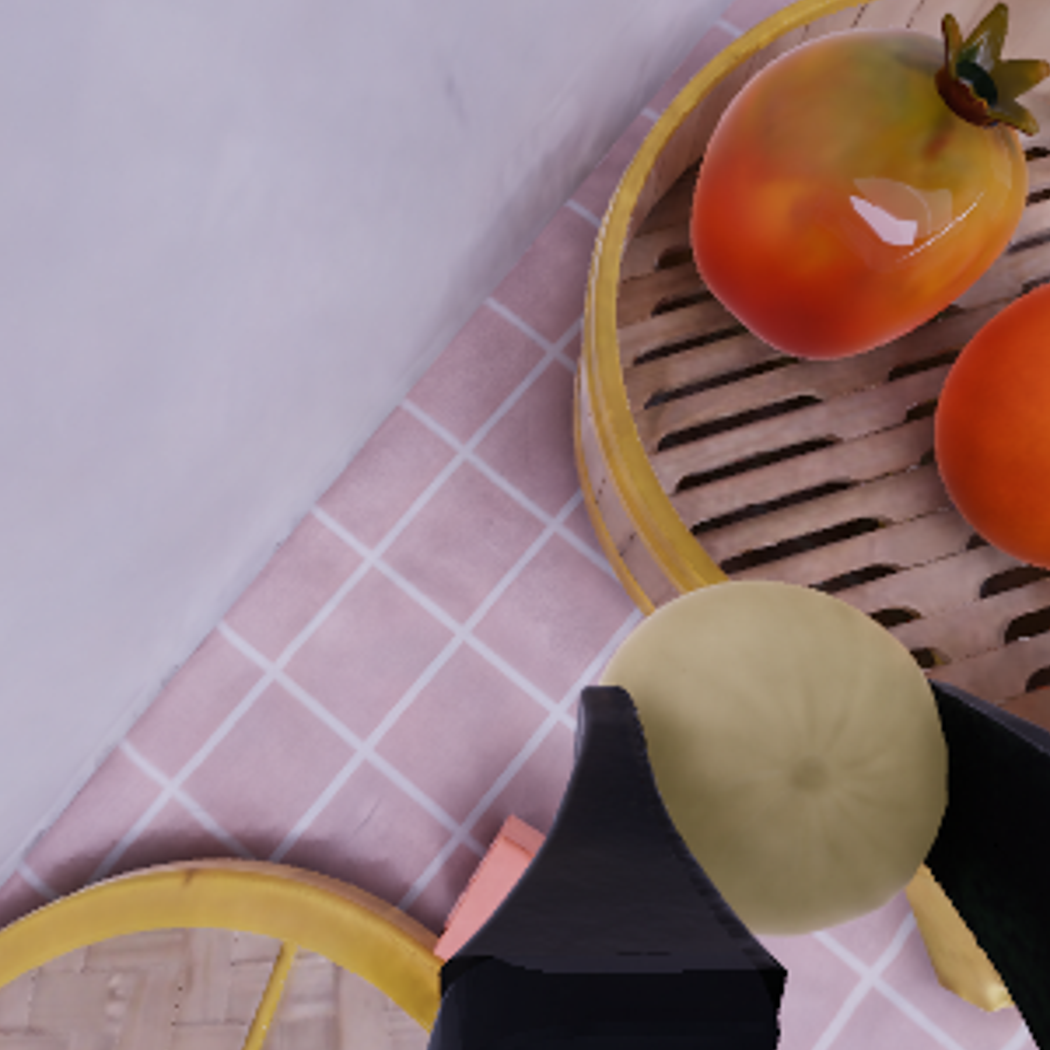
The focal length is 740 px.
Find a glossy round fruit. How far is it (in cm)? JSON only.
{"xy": [841, 190], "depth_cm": 15.9}
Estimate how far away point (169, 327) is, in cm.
14.6
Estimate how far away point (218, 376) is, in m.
0.168
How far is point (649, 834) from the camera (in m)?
0.073
